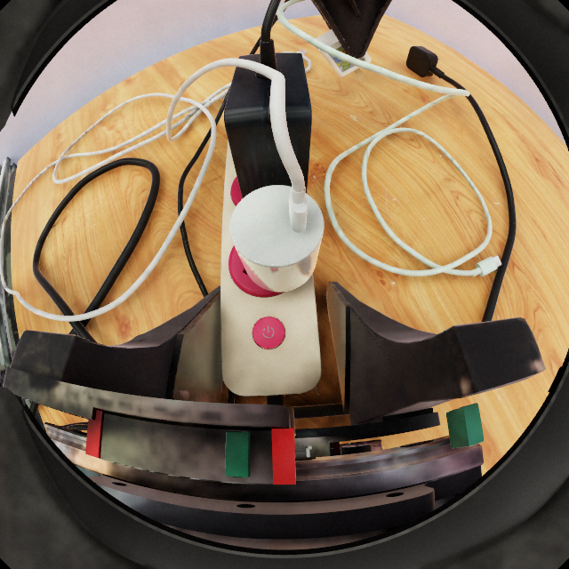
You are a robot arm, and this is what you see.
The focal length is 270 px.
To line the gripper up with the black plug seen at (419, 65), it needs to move 7 inches right.
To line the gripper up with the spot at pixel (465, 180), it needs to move 6 inches right.
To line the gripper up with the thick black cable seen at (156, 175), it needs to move 4 inches left.
